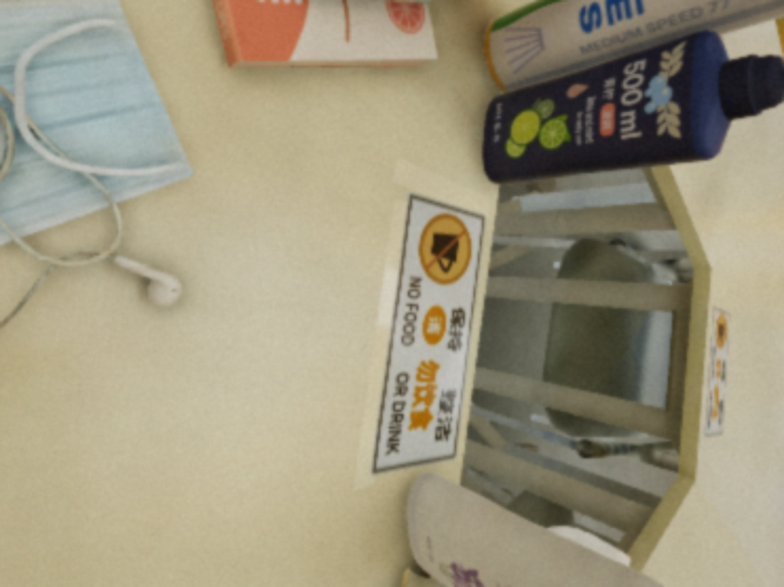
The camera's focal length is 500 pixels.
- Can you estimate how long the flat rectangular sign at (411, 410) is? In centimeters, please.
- Best guess, 22.0 cm.
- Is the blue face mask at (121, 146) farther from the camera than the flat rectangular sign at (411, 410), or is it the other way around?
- The flat rectangular sign is the farther one.
